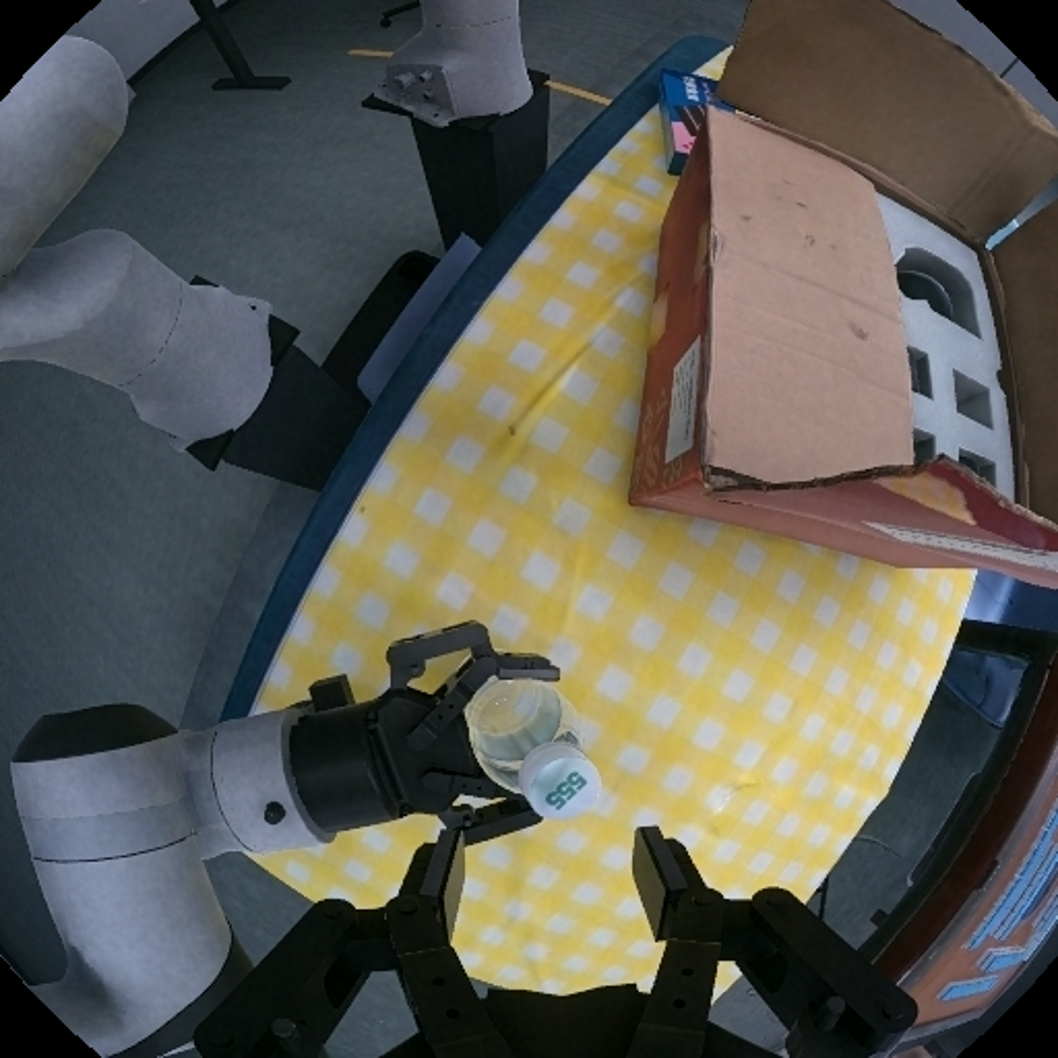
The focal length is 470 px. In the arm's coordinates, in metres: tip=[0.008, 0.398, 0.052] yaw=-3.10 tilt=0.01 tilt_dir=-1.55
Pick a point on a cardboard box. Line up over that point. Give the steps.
Cardboard box: at (753, 203)
Going straight down, the gripper lands at: (546, 799)
Gap right in the picture ≈ 0.148 m
Gap up in the picture ≈ 0.335 m
Picture right, in the arm's axes = (cos(yaw), sin(yaw)) = (cos(-3.10), sin(-3.10)) = (-0.999, -0.042)
Picture up, in the arm's axes = (-sin(yaw), cos(yaw)) = (0.042, -0.999)
Move = gap right × picture right + gap up × picture up = 0.148 × (-0.999, -0.042) + 0.335 × (0.042, -0.999) = (-0.134, -0.341) m
Target = tip + move = (0.008, 0.398) + (-0.134, -0.341) = (-0.126, 0.057) m
Length of the move = √((-0.134)² + (-0.341)²) = 0.366 m
Lined up before moving (within 0.02 m)? 0.366 ≥ 0.02, so no
